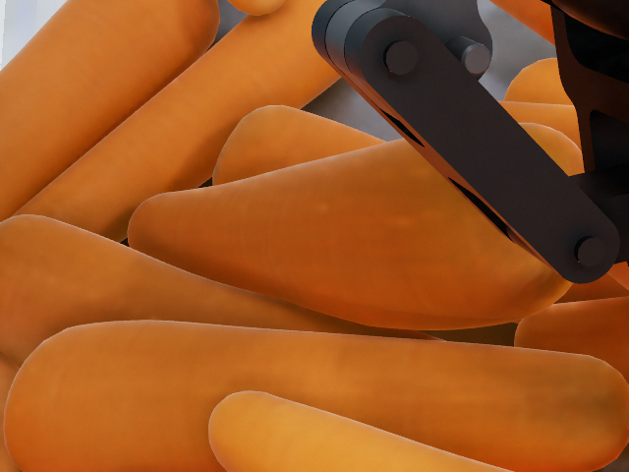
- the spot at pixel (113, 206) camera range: 39.0 cm
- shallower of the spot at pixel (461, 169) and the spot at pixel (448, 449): the spot at pixel (461, 169)
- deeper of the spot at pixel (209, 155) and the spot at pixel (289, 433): the spot at pixel (209, 155)
